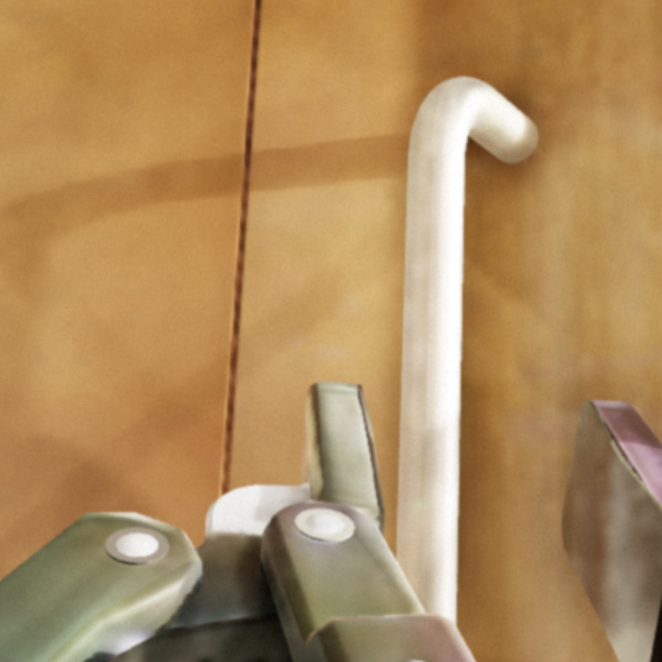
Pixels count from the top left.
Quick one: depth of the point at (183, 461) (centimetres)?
24.6 centimetres
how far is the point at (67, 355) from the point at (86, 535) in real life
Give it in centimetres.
15.7 centimetres
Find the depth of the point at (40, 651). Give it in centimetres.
10.0 centimetres
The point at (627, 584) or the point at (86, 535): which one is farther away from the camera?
the point at (627, 584)
